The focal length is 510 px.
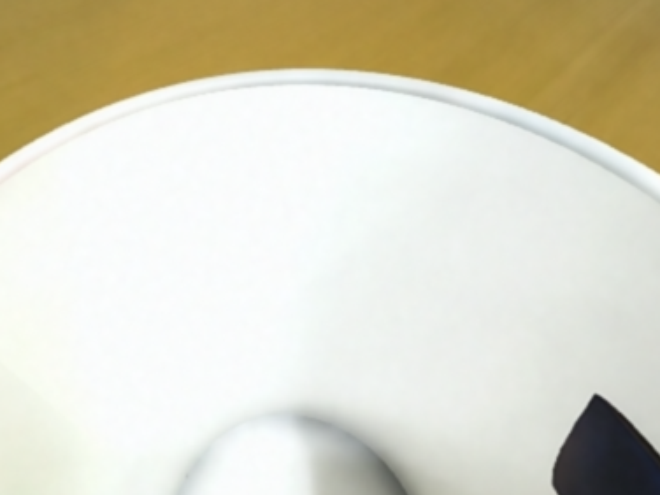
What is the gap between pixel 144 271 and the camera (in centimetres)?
8.3

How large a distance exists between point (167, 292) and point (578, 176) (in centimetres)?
6.5

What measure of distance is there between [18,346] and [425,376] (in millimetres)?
74

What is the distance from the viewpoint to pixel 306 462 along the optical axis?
0.136 m

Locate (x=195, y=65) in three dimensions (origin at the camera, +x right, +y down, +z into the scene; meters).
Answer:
(-0.093, -0.123, 0.323)

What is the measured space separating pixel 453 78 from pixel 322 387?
0.927 feet

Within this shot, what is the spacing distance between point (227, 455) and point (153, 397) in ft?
0.130

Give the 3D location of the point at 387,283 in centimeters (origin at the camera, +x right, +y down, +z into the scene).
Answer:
(0.9, 0.6, 9.6)

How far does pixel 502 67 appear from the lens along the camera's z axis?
370 mm

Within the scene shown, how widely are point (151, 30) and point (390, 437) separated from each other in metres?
0.323

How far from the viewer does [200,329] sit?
4.05 inches

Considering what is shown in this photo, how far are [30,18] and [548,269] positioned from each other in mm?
392

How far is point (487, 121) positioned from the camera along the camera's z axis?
0.221 ft

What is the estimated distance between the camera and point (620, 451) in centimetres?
7.1

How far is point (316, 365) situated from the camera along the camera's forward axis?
0.123m

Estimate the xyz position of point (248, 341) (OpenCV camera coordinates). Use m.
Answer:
(-0.019, 0.021, 0.114)

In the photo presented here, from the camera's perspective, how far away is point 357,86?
0.069 meters

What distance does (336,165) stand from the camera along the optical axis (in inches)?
3.13
